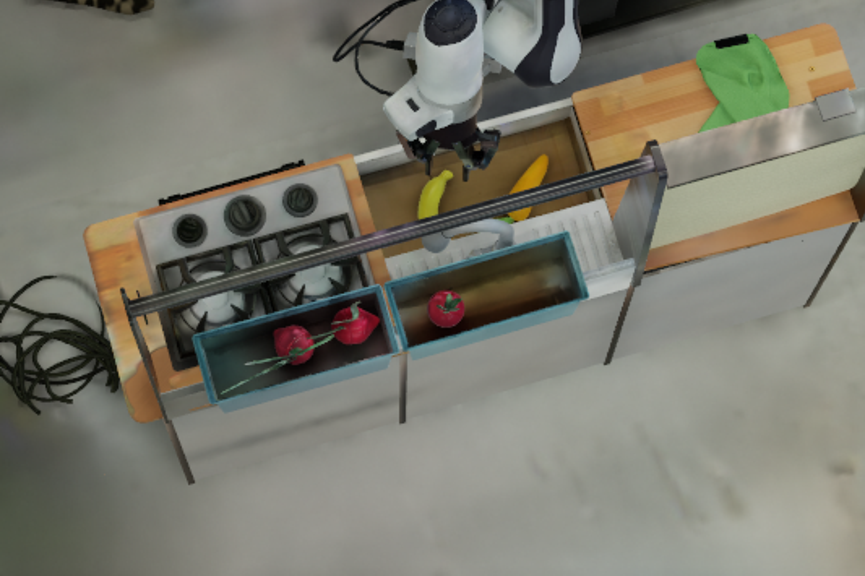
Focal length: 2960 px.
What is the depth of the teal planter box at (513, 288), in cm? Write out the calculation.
Physical size ≈ 26.2 cm
Edge pixels: (394, 322), (580, 269)
Size in pixels = √((580 - 394)² + (322 - 269)²) = 193 px
Distance = focal length · physical size / size in pixels = 2960 · 26.2 / 193 = 401.8 cm
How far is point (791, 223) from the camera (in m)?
4.197
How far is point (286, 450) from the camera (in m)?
4.607
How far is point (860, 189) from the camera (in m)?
4.138
